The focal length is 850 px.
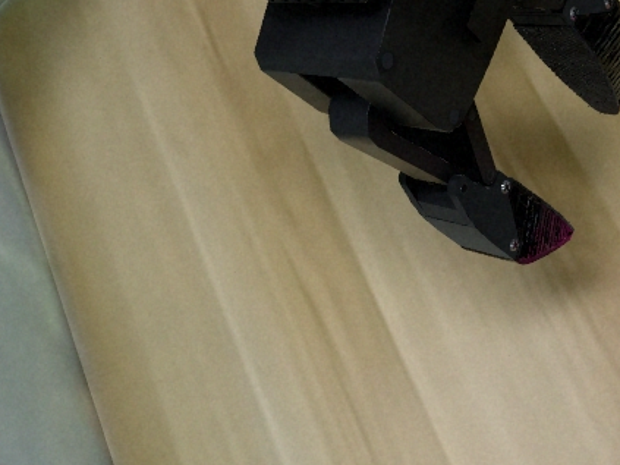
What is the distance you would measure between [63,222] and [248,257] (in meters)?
0.139

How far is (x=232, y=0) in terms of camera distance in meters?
0.578

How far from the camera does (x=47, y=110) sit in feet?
1.985

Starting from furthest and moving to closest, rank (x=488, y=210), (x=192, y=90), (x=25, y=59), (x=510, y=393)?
(x=25, y=59) > (x=192, y=90) > (x=510, y=393) > (x=488, y=210)

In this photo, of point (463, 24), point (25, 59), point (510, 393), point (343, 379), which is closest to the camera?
point (463, 24)

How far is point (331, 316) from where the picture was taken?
1.650ft

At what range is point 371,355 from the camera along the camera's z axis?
0.490m

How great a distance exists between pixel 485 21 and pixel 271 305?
0.294m

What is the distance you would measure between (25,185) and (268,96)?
0.608 ft

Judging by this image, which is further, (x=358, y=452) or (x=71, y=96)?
(x=71, y=96)

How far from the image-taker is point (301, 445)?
49.0 cm

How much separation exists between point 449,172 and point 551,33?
0.080 meters

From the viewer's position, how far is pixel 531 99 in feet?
1.627

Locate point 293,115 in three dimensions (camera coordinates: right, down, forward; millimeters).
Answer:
(-10, -75, 543)

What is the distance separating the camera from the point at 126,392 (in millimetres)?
534

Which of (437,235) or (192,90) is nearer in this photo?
(437,235)

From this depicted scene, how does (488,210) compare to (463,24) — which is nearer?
(463,24)

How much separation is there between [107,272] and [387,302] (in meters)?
0.190

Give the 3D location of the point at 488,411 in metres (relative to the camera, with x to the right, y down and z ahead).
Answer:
(0.098, 0.098, 0.462)

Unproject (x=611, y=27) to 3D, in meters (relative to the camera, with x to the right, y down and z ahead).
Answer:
(0.120, -0.082, 0.335)

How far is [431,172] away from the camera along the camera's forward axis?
283 mm

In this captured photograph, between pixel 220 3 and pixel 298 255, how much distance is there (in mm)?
189

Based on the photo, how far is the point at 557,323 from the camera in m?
0.461
